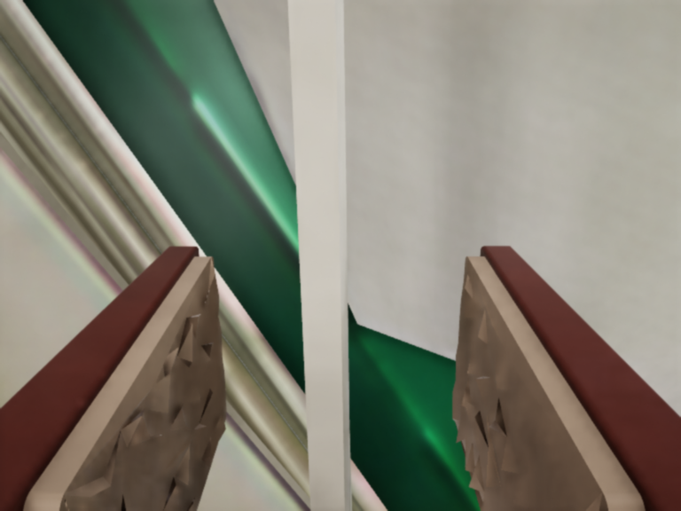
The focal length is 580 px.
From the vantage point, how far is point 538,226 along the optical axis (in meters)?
0.19

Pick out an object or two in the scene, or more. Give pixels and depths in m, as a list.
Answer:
- long cardboard strip (326, 275): 0.043 m

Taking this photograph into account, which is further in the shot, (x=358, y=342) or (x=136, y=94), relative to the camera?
(x=358, y=342)

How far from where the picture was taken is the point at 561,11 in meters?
0.17

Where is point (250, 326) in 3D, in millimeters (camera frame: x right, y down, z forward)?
(-32, 26, 206)

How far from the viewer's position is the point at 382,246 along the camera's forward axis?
194mm

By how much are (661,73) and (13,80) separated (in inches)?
7.23

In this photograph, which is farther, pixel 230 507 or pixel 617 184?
pixel 617 184

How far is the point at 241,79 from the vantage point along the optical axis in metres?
0.18

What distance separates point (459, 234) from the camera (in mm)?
193

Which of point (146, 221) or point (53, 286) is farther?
point (146, 221)

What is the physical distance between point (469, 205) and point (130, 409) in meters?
0.16

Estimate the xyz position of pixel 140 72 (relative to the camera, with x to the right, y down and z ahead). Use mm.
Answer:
(-62, -57, 178)

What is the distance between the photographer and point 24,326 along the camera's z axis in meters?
0.14

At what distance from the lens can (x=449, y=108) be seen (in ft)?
0.58

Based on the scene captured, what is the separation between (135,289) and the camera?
0.06 meters

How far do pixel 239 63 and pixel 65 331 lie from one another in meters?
0.09

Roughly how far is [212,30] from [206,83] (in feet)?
0.05
